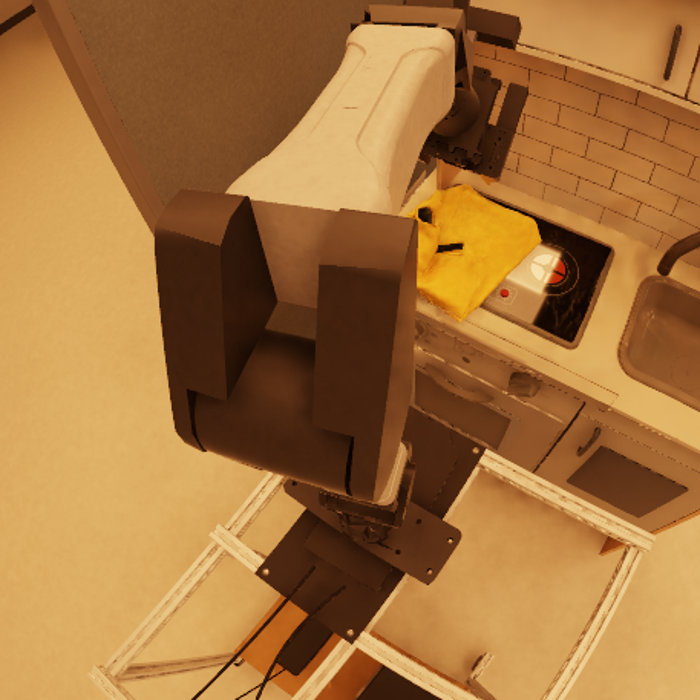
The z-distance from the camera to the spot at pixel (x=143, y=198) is 55.5 centimetres.
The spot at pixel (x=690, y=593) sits 99.6 centimetres from the camera.
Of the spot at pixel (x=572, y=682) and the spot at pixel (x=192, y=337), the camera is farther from the spot at pixel (x=572, y=682).
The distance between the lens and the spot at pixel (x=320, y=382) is 17.6 centimetres.
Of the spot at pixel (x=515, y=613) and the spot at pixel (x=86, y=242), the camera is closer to the spot at pixel (x=515, y=613).
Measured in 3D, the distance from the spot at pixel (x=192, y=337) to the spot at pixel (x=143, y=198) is 44.7 centimetres.
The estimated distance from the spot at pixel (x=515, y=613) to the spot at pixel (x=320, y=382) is 113.9 centimetres.
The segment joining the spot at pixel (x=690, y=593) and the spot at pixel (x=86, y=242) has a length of 225.5 centimetres.
